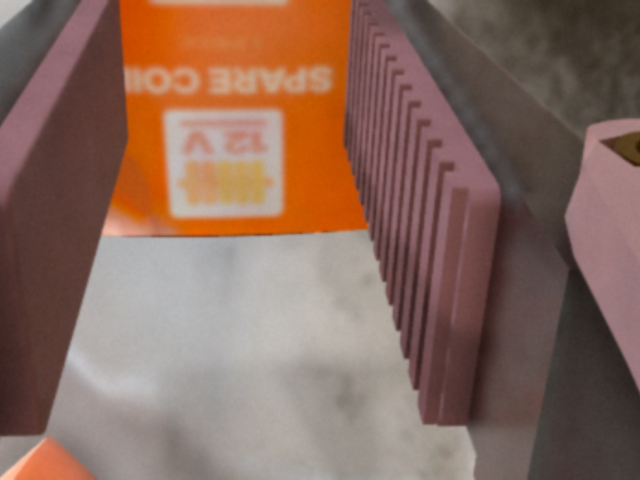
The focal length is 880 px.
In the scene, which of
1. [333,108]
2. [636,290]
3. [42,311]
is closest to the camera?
[636,290]

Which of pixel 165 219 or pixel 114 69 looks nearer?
pixel 114 69

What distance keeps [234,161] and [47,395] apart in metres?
0.086

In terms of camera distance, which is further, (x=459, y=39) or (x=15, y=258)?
(x=459, y=39)

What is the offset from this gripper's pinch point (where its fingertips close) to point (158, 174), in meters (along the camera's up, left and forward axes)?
(-0.010, 0.016, 0.038)

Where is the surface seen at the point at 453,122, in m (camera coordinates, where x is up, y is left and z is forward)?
(0.009, -0.010, 0.066)

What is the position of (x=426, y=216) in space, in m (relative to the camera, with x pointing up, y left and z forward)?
(0.002, -0.008, 0.063)

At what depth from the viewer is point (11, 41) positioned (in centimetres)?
7.7

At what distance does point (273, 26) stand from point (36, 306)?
8.6 centimetres

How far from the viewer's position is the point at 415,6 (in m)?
0.094

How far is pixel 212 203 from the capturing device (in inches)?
5.81

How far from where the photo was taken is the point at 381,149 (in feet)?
0.272

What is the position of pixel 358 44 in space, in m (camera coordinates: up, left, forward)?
(0.022, -0.004, 0.098)

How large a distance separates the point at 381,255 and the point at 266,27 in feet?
0.210

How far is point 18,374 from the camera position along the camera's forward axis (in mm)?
59

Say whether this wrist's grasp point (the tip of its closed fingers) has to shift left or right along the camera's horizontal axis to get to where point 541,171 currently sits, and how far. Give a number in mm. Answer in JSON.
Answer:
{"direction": "right", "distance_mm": 24}

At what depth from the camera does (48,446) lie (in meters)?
0.206

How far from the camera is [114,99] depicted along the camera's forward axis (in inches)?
3.87

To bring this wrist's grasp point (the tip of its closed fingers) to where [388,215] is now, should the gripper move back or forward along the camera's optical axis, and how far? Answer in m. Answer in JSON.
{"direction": "back", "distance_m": 0.027}

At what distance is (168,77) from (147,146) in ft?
0.040

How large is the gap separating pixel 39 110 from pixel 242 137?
0.079m

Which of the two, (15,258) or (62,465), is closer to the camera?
(15,258)

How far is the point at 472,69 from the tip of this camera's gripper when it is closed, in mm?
40

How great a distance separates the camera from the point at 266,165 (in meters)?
0.146

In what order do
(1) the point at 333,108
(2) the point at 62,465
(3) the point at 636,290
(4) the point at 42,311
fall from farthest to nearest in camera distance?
(2) the point at 62,465, (1) the point at 333,108, (4) the point at 42,311, (3) the point at 636,290

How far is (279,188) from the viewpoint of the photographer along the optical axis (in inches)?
5.82
